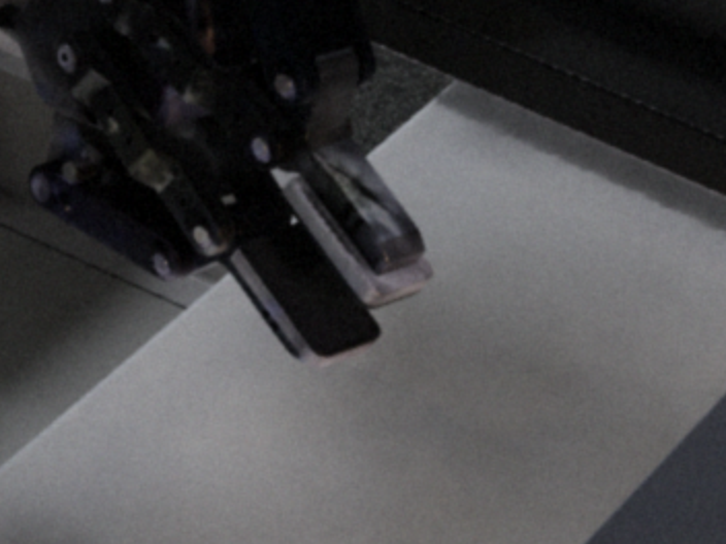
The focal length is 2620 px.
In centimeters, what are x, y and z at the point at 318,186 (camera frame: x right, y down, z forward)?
(-1.0, -2.0, 62.0)

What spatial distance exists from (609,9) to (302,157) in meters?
0.230

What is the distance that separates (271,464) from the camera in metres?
0.738

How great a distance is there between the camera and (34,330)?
43.05 inches

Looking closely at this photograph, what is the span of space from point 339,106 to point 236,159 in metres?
0.044

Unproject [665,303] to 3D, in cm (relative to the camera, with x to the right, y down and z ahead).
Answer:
(9.2, 1.0, 80.2)

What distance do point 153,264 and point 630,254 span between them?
210 millimetres

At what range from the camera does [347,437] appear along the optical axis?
29.46 inches

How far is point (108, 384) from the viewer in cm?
76.3

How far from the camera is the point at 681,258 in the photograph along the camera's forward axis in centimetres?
82.0

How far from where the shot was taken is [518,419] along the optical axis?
75.7 centimetres

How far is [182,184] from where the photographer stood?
645 millimetres

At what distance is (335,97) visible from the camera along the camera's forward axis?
24.35 inches

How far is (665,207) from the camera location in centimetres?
84.1

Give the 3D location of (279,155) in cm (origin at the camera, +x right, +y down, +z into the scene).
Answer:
(-2.0, -2.7, 61.8)
